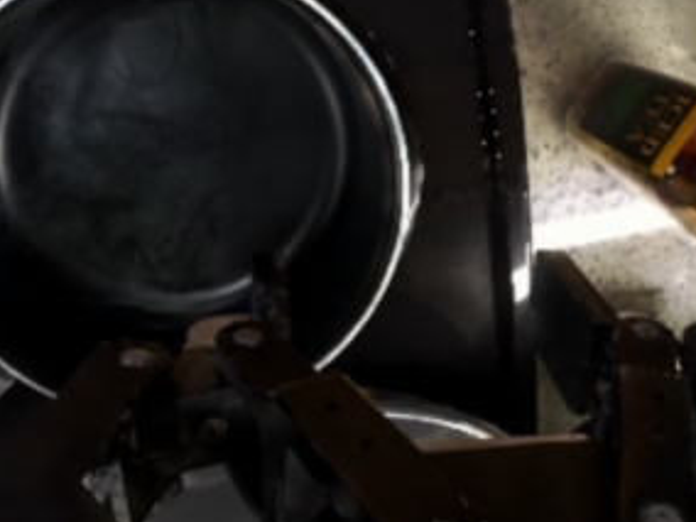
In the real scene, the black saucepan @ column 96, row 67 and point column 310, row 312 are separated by 150 millimeters, point to point.
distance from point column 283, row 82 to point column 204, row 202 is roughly 70 millimeters
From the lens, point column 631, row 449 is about 88 millimeters away.
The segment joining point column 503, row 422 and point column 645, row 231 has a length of 163 millimeters.
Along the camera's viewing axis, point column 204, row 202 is 354 millimeters out.
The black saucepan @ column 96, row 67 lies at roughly 318 millimeters from the camera.
